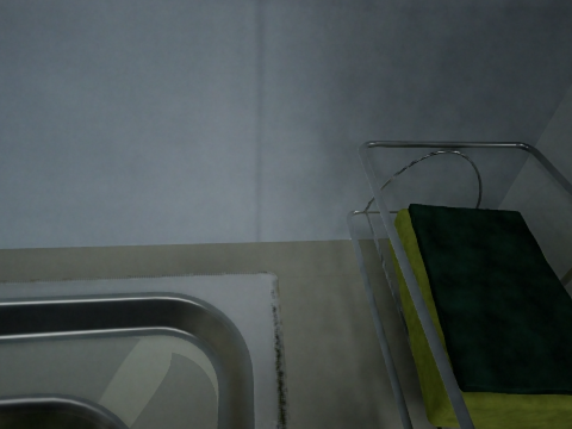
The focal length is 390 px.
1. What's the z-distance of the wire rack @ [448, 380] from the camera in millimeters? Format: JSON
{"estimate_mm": 108}
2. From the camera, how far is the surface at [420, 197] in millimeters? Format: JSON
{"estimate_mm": 227}
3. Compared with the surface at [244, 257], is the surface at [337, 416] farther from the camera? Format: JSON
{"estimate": false}
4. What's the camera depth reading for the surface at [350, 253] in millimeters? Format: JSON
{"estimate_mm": 240}
